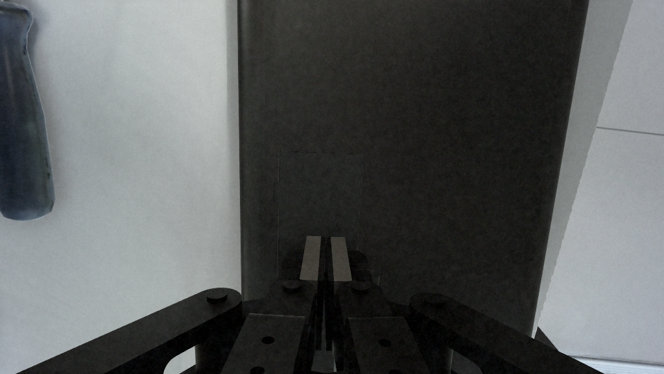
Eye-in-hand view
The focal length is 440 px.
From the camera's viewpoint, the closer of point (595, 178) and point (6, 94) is point (6, 94).
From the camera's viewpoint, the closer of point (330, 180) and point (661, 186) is point (330, 180).
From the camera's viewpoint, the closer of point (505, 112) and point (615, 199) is point (505, 112).
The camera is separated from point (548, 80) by 0.162 m.
